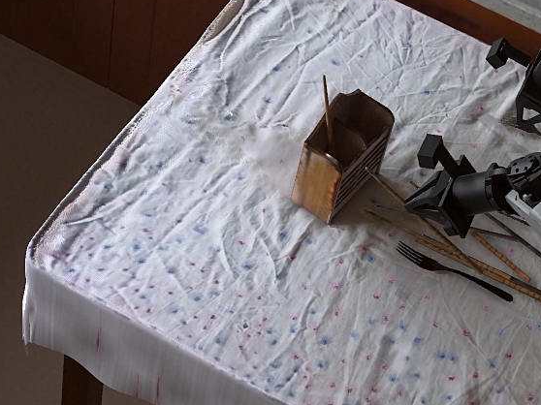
<question>Depth to the brown wooden utensil holder seen at <357, 152>, please. Use feet. Number only.</question>
<answer>7.8</answer>
<question>Say the depth of the dark fork seen at <500, 293>. Use feet. Number only.</question>
<answer>7.8</answer>
<question>How far does the wooden chopstick seen at <477, 267> sit from the brown wooden utensil holder seen at <357, 152>? Use feet. Number only.</question>
<answer>0.8</answer>
<question>Please report the distance between the lens and the wooden chopstick seen at <477, 267>. Use feet. Number only.</question>
<answer>7.6</answer>
